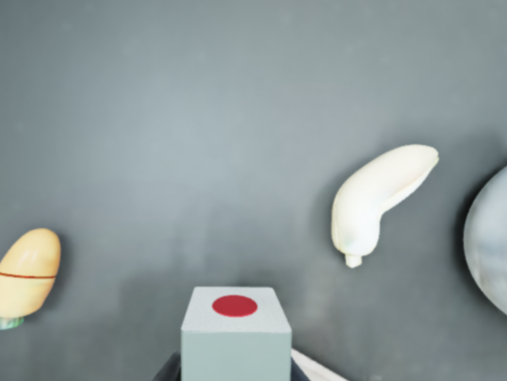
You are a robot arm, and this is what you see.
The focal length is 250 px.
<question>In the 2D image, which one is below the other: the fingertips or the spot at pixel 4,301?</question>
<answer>The fingertips.</answer>
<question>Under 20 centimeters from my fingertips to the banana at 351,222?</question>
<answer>Yes.</answer>
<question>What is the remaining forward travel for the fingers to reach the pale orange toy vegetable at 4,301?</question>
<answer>Approximately 4.0 centimeters.</answer>
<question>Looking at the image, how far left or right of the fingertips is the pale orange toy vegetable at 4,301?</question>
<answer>Left 14.2 centimeters.</answer>
